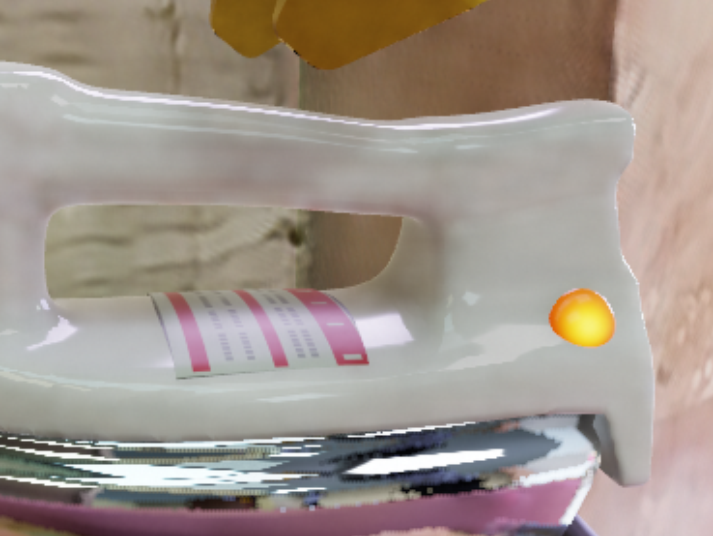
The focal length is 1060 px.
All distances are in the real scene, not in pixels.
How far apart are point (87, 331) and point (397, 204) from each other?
0.276 ft

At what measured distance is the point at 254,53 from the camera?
0.921 ft

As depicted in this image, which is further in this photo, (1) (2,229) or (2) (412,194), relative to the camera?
(2) (412,194)

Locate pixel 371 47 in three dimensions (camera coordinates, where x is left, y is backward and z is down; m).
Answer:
(-0.003, -0.207, -0.043)

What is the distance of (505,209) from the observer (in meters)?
0.275

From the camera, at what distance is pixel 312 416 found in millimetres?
246

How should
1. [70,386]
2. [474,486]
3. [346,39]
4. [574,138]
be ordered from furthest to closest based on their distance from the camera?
[574,138] → [474,486] → [70,386] → [346,39]

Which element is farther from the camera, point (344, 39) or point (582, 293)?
point (582, 293)

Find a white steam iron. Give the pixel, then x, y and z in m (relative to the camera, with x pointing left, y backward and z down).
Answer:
(391, 374), at (-0.008, -0.255, 0.026)

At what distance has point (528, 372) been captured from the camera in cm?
26.7

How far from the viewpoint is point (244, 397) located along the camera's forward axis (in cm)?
24.2

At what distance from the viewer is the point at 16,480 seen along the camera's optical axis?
0.761 ft

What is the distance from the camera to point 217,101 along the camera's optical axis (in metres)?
0.261

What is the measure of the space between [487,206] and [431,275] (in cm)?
2.3

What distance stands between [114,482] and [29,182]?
0.235 feet

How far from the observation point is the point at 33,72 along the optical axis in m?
0.241

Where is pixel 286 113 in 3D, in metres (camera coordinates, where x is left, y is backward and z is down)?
(0.017, -0.263, -0.038)
